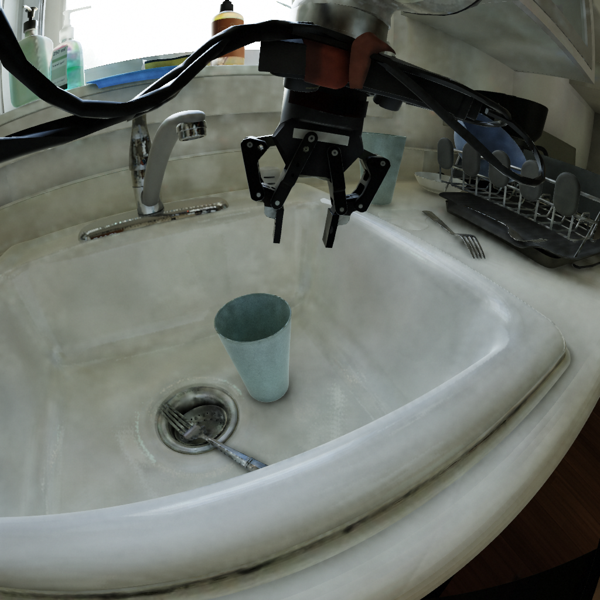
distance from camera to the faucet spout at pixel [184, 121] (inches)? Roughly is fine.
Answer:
approximately 8 inches
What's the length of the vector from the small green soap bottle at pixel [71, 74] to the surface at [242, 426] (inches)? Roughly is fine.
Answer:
approximately 25 inches
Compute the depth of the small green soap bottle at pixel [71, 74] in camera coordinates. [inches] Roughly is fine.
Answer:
approximately 12 inches
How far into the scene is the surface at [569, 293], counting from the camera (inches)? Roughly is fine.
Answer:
approximately 11 inches
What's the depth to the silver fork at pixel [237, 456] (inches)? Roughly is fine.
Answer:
approximately 12 inches
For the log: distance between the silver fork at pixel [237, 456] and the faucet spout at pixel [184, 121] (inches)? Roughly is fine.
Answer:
approximately 14 inches
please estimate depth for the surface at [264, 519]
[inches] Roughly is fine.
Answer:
approximately 4 inches
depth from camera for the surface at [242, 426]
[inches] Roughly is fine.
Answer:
approximately 14 inches
